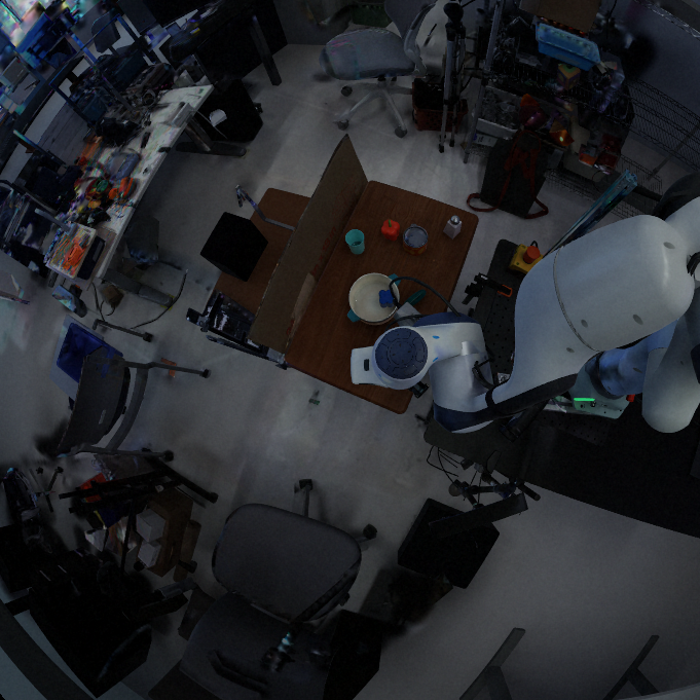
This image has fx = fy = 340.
Camera distance of the dark grey backpack at [513, 178]?
A: 58.1in
B: 32.2in
=> A
I want the one farther from the camera, the spot at pixel [679, 347] or the spot at pixel [507, 484].
A: the spot at pixel [507, 484]
B: the spot at pixel [679, 347]
=> A
the depth at the spot at pixel [251, 507]?
A: 21.5in
B: 5.1in
C: 44.2in
D: 10.4in
=> C
What is the distance between the dark grey backpack at [513, 178] and the spot at pixel [251, 507], measured point to point?
A: 147.7in
B: 75.2in
C: 289.9in
=> B
So how far is the spot at pixel [419, 551] from the spot at pixel [329, 479]?
A: 31.6in
B: 21.6in
C: 46.2in
=> B
Which one is closer up, the spot at pixel [419, 551] or the spot at pixel [329, 479]?
A: the spot at pixel [419, 551]
B: the spot at pixel [329, 479]
=> A
Depth to the spot at pixel [292, 195], please.
A: 10.5in
B: 16.9in
C: 27.1in
D: 43.5in
=> D
